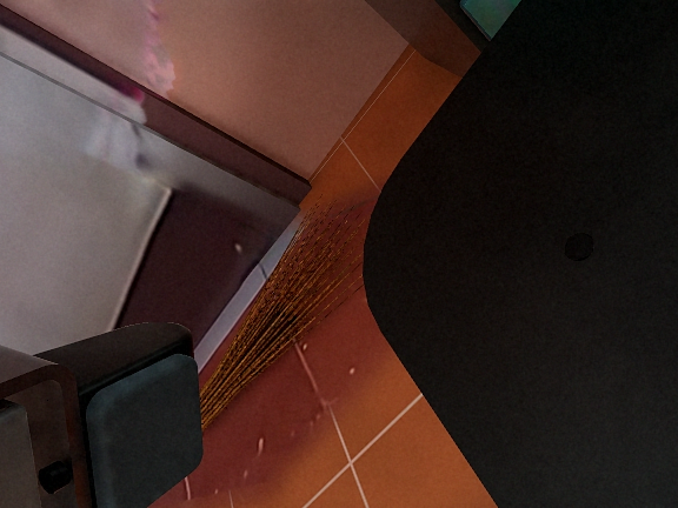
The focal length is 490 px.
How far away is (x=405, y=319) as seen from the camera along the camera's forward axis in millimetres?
263

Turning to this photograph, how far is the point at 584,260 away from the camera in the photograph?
0.659ft

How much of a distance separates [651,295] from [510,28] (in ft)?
0.593

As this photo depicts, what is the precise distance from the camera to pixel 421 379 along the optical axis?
0.794 ft

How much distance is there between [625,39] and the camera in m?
0.222

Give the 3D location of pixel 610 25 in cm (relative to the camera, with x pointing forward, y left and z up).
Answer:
(23.1, -13.2, 11.2)

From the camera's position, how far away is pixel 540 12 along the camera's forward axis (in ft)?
0.877

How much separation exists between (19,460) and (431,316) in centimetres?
20.6

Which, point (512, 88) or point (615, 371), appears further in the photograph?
point (512, 88)

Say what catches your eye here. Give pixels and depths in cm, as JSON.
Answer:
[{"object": "broom", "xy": [212, 394], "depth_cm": 105.4}]

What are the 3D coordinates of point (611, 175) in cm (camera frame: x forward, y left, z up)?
(20.4, -11.8, 3.4)

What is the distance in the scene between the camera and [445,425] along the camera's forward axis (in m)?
0.223

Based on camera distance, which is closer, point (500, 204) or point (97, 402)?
point (97, 402)

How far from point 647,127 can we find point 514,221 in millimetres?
68

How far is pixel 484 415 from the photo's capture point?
0.692ft

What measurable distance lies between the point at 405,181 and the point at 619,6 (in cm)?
14.2

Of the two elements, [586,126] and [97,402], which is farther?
[586,126]

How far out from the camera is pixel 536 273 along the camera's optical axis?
215mm
